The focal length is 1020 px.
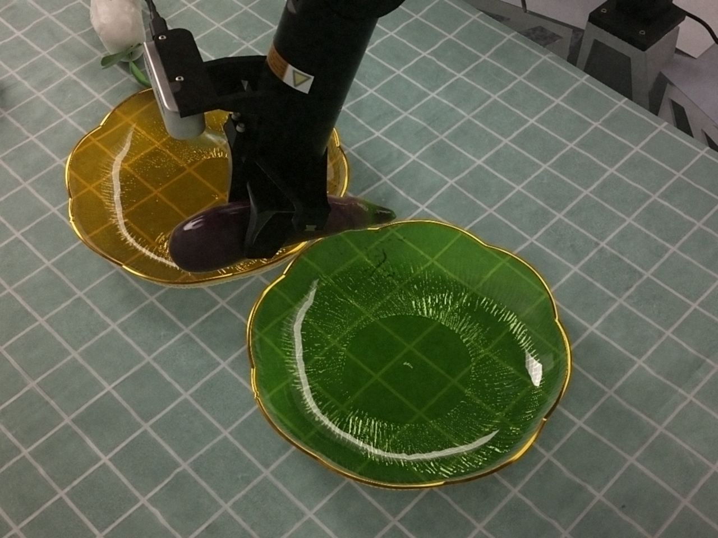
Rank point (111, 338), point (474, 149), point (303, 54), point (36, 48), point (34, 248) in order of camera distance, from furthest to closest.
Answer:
point (36, 48)
point (474, 149)
point (34, 248)
point (111, 338)
point (303, 54)

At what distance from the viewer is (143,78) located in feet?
3.28

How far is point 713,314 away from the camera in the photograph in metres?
0.85

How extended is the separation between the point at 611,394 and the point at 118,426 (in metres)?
0.38

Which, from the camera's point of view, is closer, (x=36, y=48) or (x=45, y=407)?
(x=45, y=407)

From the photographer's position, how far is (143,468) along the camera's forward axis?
763 mm

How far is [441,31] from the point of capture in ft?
3.53

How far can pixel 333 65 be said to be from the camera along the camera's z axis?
62.7cm

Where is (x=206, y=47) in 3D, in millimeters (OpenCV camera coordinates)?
(-159, -231, 1064)

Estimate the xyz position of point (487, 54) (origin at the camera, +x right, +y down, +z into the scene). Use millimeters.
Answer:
(132, -222, 1053)

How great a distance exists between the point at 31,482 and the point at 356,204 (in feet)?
1.04

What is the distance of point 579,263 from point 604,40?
12.81 inches

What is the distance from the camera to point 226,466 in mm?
764

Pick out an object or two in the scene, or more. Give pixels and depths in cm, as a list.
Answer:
- white radish [120,24]: 101.1 cm
- green plate [372,349]: 82.4 cm

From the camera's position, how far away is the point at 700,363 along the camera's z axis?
816 millimetres

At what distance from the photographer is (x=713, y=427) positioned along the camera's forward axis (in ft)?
2.56

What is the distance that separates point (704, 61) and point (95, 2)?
64.4 centimetres

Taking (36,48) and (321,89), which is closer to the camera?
(321,89)
